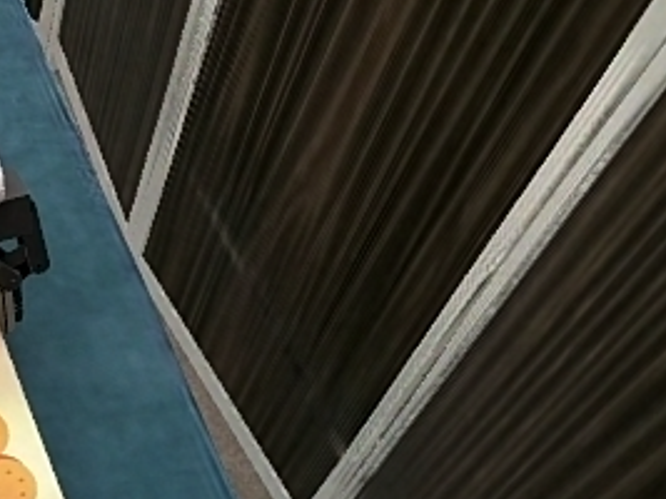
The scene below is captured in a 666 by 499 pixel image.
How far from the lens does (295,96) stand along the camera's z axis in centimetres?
117.9

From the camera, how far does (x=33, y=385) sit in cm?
69.6

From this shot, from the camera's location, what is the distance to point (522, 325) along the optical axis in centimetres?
96.2

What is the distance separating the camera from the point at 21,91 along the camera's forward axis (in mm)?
855

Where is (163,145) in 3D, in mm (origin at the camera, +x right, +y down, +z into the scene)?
(-235, -143, 1447)

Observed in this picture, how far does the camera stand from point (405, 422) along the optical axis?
1171 millimetres

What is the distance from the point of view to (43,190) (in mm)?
799

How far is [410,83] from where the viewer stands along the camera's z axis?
102.8cm

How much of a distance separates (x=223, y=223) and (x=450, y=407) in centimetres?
44.0

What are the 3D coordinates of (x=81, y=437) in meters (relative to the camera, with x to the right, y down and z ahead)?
(-0.165, 0.123, 0.685)

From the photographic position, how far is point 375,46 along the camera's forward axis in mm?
1050

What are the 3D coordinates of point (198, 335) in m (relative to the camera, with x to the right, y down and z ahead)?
(-0.198, 0.125, 1.541)

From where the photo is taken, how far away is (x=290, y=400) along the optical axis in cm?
138.2
